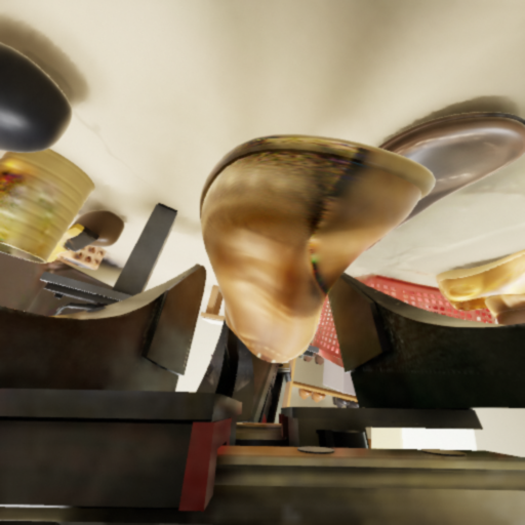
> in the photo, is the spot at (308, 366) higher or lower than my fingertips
The spot at (308, 366) is lower in the photo.
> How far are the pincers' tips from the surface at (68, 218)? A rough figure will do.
The gap from the gripper tips to the surface at (68, 218) is around 0.43 m.
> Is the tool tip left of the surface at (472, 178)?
yes
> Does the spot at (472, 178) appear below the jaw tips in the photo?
No.
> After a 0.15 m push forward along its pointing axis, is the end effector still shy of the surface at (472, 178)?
no
